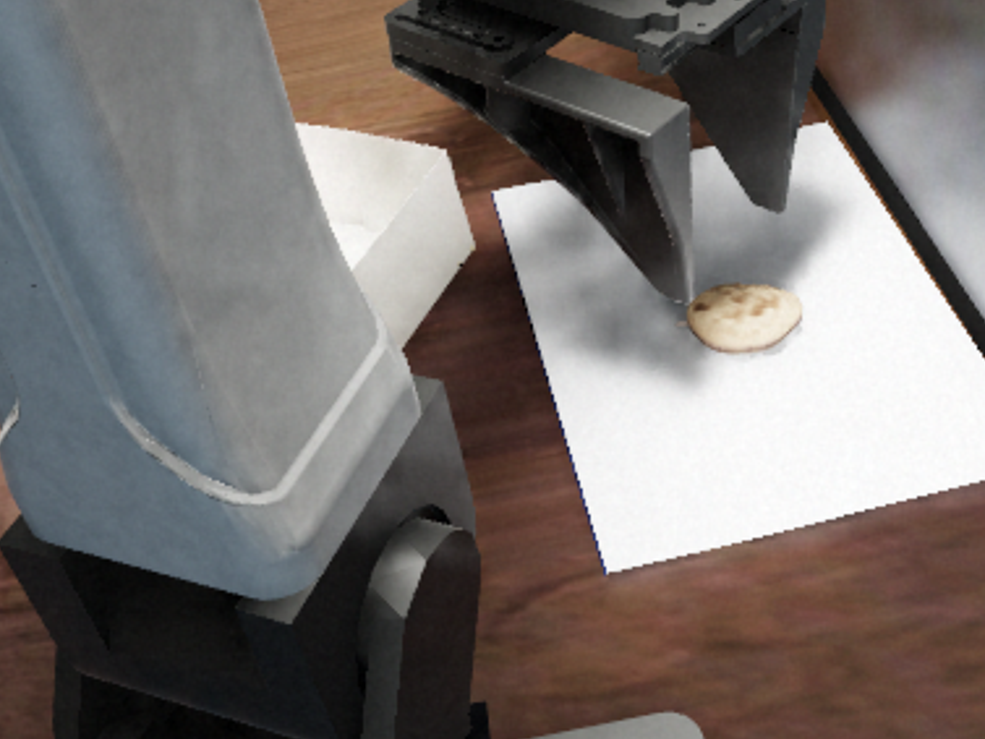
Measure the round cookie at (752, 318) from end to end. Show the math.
Physical span ≈ 4.1 cm
Endpoints: (687, 318), (802, 318)
Span in the image = 802 - 687 = 115 px
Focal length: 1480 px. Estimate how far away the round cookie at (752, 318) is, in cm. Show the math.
Depth = focal length × physical span / span in the image = 1480 × 4.1 / 115 = 52.8 cm
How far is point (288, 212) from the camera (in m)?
0.258
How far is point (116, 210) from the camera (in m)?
0.217
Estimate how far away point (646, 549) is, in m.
0.461
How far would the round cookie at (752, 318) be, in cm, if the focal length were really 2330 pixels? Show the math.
Depth = focal length × physical span / span in the image = 2330 × 4.1 / 115 = 83.1 cm
